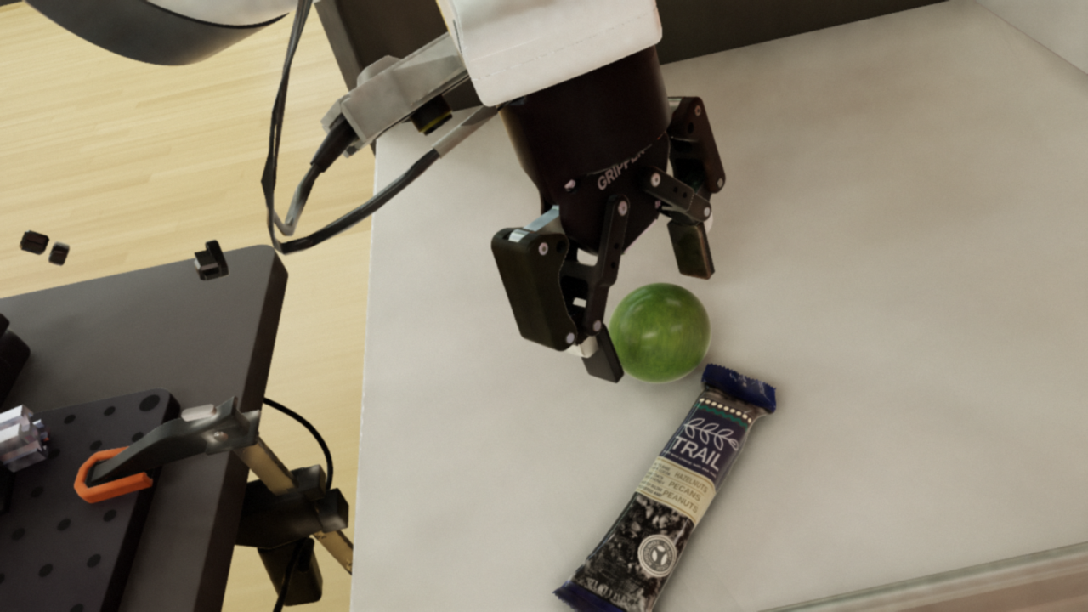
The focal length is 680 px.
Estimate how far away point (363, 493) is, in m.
0.396
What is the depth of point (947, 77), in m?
0.588
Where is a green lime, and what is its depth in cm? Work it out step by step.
Location: (643, 336)
Edges: (643, 285), (680, 378)
Apparent size = √((680 − 643)² + (378 − 285)²) = 100 px
True size ≈ 5.7 cm
Distance = focal length × true size ÷ apparent size = 680 × 5.7 ÷ 100 = 38.8 cm
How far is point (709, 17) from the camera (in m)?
0.655
